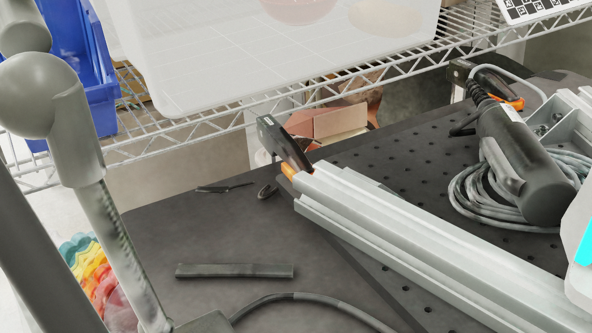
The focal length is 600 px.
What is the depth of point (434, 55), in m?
1.46
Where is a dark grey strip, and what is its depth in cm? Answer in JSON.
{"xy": [248, 271], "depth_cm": 47.6}
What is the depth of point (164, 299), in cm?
46.5
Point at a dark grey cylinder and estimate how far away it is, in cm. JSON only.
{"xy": [528, 171], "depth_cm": 47.2}
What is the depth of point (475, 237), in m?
0.43
